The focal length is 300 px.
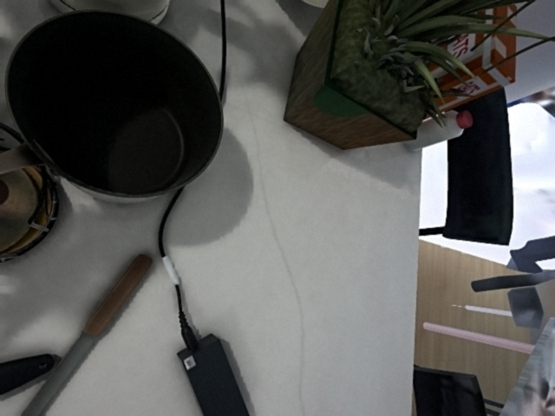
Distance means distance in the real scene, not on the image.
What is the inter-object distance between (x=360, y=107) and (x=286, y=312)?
0.979ft

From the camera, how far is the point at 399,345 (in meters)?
0.542

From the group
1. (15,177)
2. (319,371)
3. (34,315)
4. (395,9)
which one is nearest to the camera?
(15,177)

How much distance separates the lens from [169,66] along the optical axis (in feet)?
1.074

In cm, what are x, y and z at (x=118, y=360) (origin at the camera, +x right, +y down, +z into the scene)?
(-17.4, 16.8, 33.1)

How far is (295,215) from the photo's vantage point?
469mm

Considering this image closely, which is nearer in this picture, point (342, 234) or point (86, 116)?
point (86, 116)

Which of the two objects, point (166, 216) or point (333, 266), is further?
point (333, 266)

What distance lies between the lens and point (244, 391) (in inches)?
15.54

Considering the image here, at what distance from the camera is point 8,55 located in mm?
319

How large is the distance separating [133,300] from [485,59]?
0.559 m

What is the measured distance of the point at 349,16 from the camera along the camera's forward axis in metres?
0.364

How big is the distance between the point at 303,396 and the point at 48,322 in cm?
33.5

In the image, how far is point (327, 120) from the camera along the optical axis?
1.435ft

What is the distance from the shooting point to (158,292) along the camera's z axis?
1.180ft

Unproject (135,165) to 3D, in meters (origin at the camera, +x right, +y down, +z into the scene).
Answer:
(-0.170, -0.050, 0.362)

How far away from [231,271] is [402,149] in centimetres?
43.5
